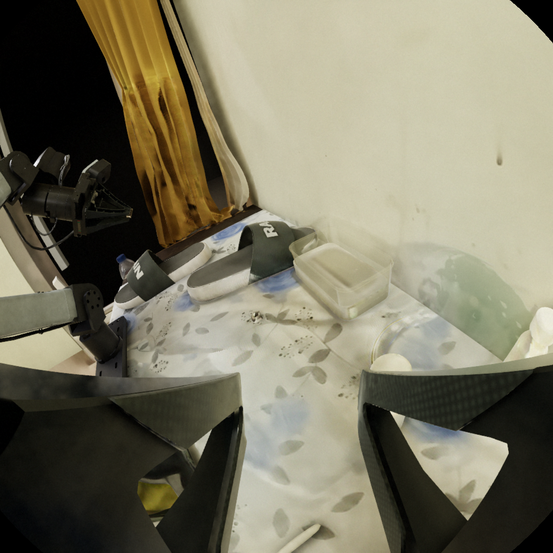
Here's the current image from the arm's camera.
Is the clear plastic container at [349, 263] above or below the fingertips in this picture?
above
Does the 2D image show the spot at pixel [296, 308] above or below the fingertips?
above
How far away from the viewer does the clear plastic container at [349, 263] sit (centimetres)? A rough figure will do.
39 cm
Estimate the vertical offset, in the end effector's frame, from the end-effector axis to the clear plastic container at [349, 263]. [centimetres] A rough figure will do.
5 cm up
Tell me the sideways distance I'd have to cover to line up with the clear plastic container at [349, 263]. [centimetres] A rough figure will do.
11 cm right
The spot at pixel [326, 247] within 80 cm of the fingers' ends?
yes
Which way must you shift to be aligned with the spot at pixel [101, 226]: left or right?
left
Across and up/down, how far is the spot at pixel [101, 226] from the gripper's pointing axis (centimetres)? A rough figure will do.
31 cm left, then 11 cm up
